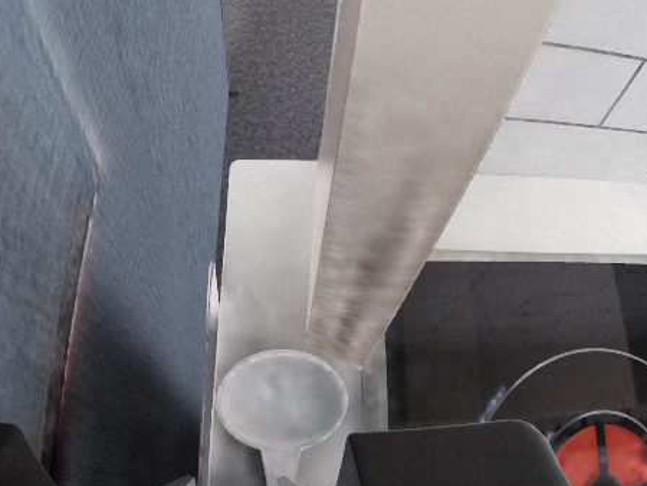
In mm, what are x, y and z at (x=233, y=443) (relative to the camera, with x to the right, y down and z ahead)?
(-28, 64, 167)

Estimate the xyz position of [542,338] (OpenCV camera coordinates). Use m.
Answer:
(0.079, 0.034, 0.187)

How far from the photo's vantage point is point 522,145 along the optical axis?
20.3 centimetres

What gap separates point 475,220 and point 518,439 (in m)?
0.17

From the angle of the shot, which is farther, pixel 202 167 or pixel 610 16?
pixel 202 167

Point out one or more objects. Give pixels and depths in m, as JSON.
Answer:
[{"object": "grey ladle", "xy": [289, 407], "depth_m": 0.171}]

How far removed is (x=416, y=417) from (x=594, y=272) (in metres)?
0.09

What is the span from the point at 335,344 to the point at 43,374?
0.430 ft

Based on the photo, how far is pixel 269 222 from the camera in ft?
0.67

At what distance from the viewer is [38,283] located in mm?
207

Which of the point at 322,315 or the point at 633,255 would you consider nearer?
the point at 322,315

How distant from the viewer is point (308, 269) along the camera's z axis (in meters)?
0.20

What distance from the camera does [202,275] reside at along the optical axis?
0.72 m

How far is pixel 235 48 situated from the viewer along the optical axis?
3.599 feet

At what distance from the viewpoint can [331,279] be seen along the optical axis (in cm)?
13.1

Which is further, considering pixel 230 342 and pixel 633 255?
pixel 633 255

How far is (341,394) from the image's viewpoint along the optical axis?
0.16 m

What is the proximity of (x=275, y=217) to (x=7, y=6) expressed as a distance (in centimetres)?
12.7
